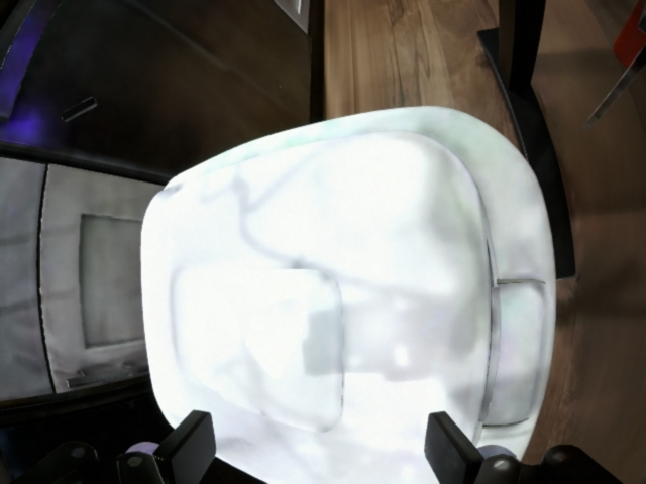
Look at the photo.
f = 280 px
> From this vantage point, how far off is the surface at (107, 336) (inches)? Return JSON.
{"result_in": 11.9}
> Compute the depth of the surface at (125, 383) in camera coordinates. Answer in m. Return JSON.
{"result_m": 0.322}
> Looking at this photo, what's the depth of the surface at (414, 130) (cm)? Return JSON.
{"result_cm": 15.5}
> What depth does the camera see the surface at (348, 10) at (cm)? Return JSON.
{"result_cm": 83.7}
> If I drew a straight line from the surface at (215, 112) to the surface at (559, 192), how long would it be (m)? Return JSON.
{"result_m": 0.732}
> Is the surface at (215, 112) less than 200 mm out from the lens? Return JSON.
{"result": false}
